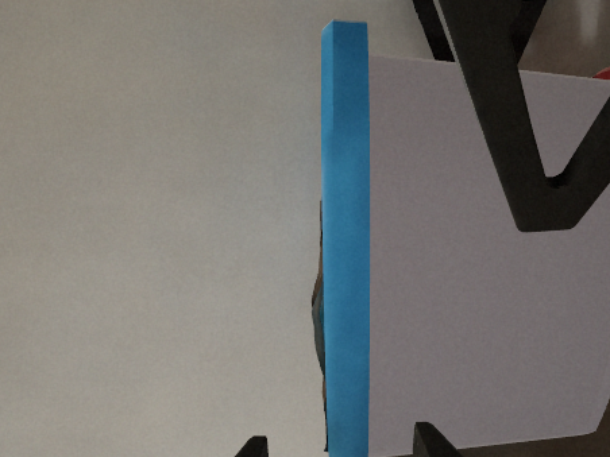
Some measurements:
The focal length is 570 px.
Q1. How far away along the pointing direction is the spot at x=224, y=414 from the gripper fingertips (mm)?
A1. 173

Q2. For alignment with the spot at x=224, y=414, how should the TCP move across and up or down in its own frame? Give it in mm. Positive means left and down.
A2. [63, 136]

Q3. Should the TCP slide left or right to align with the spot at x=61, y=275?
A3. left

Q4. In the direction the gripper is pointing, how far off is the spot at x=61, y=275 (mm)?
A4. 168

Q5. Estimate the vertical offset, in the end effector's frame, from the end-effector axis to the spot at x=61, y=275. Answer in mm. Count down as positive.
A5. 45

